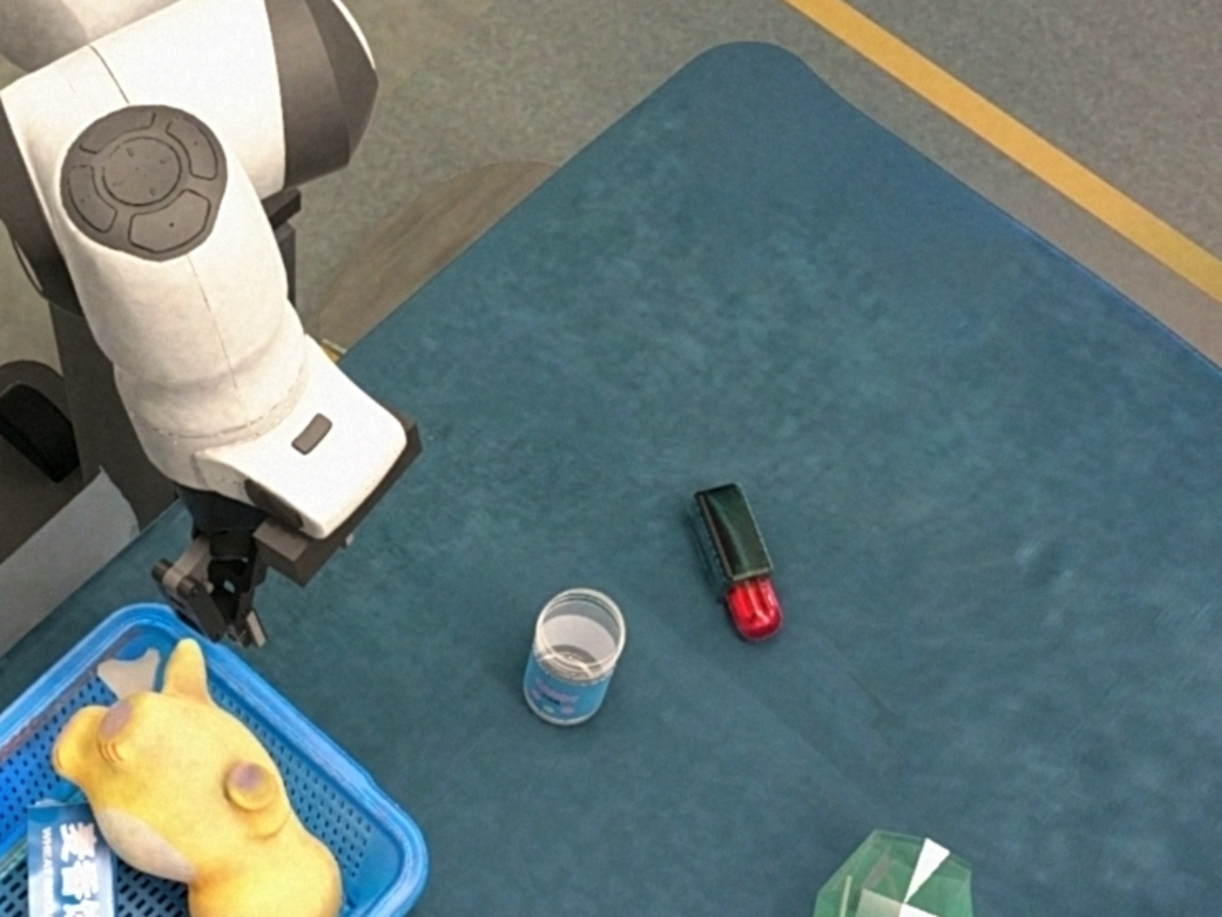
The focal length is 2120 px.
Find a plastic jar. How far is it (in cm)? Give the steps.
Position in the image: (564, 632)
Opposite edges: (532, 643), (613, 670)
Size in pixels = √((613 − 532)² + (670 − 643)²) = 85 px
True size ≈ 5.4 cm
Depth = focal length × true size / size in pixels = 2120 × 5.4 / 85 = 134.7 cm
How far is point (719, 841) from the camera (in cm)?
139.2
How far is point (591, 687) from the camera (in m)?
1.363
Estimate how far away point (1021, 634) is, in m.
1.459
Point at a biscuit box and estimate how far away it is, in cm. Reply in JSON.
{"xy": [55, 883], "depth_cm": 132.1}
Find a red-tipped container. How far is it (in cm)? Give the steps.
Position in the image: (730, 547)
Opposite edges: (710, 488), (744, 581)
Size in pixels = √((744 − 710)² + (581 − 488)²) = 99 px
True size ≈ 7.1 cm
Depth = focal length × true size / size in pixels = 2120 × 7.1 / 99 = 152.0 cm
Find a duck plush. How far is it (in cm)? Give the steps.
Position in the image: (174, 773)
Opposite edges: (124, 860), (273, 764)
Size in pixels = √((273 − 124)² + (860 − 764)²) = 177 px
True size ≈ 10.8 cm
Depth = focal length × true size / size in pixels = 2120 × 10.8 / 177 = 129.4 cm
